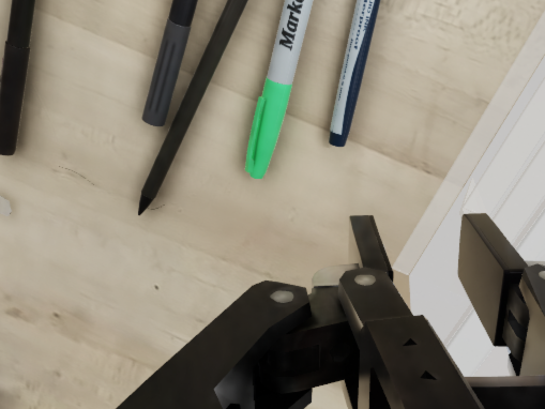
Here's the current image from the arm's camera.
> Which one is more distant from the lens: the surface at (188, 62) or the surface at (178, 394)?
The surface at (188, 62) is deeper.
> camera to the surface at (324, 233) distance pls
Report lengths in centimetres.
About 30.7 cm from the camera.
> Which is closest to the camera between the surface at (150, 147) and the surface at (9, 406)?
the surface at (150, 147)
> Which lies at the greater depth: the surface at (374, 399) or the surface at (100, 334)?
Farther: the surface at (100, 334)
